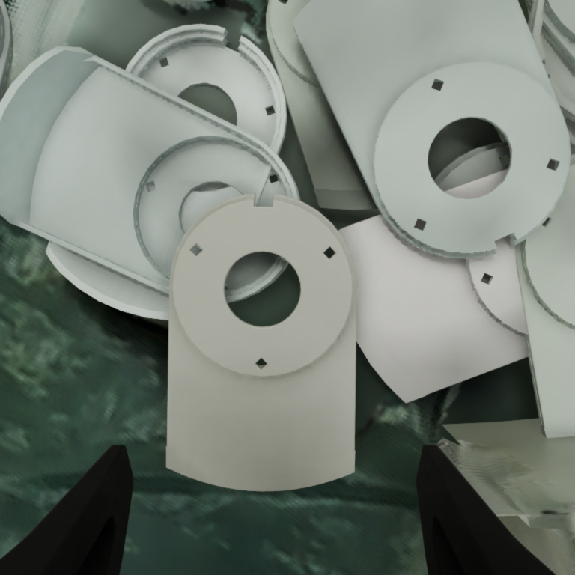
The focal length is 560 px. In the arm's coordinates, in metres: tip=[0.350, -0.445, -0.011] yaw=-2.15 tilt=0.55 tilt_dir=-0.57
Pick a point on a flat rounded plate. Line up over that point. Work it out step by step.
Flat rounded plate: pixel (312, 400)
Spot straight below the gripper: (278, 419)
Error right in the image ≈ 0.011 m
Error up in the image ≈ 0.006 m
Image right, in the arm's axes = (cos(yaw), sin(yaw)) = (cos(-2.15), sin(-2.15)) = (-0.547, -0.837)
Image up, in the arm's axes = (-sin(yaw), cos(yaw)) = (0.837, -0.547)
Move = error right × image right + error up × image up = 0.011 × (-0.547, -0.837) + 0.006 × (0.837, -0.547) = (-0.001, -0.012) m
Goal = tip + move = (0.350, -0.445) + (-0.001, -0.012) = (0.349, -0.457) m
Length of the move = √((-0.001)² + (-0.012)²) = 0.012 m
Lined up before the move (within 0.02 m)? 0.012 < 0.02, so yes
